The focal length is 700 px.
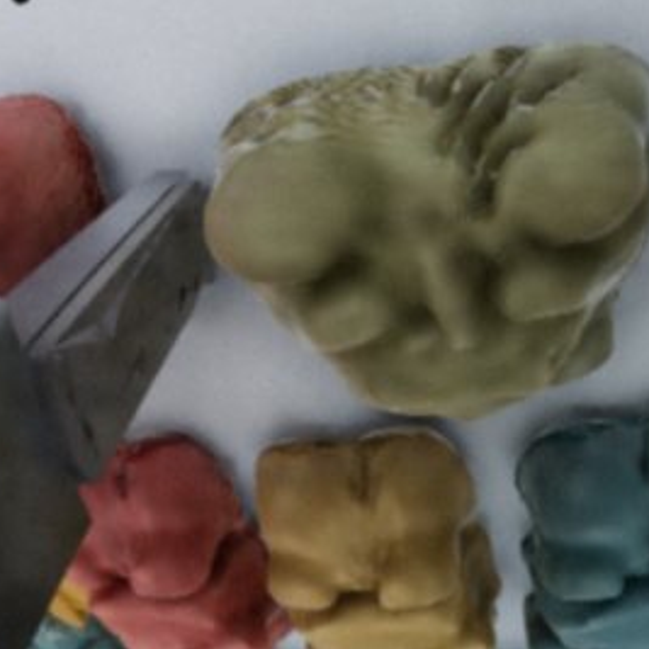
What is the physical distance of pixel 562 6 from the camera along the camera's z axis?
0.221 feet

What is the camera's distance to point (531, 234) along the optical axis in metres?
0.06

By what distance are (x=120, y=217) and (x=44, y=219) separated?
1.2cm

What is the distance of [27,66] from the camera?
3.33 inches

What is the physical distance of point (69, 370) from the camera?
5.8 centimetres

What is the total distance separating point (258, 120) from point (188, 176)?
0.73 inches

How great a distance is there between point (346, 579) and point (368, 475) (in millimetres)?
16

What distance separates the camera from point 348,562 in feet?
0.32

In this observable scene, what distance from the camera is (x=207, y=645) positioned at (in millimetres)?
116

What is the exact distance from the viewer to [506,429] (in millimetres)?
102

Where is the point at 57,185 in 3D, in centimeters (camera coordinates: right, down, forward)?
(-3.3, -1.5, 8.1)

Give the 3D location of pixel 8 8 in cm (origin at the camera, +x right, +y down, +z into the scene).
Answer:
(-4.4, -3.8, 8.0)

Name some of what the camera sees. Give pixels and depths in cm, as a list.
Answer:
- yellow bear [399,562]: 9.4 cm
- teal bear [623,521]: 8.7 cm

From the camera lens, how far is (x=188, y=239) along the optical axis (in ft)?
0.27
